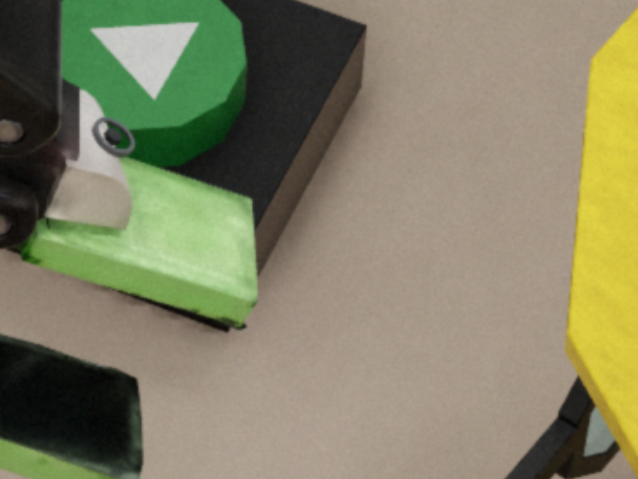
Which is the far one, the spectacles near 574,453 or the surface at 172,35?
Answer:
the surface at 172,35
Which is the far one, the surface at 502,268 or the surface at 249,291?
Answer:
the surface at 502,268
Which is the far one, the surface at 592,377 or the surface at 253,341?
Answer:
the surface at 253,341
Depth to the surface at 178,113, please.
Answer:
912 mm
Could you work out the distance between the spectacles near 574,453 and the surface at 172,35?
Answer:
260 mm
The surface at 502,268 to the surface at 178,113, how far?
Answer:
83 mm
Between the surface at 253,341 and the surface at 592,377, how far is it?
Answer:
310 mm
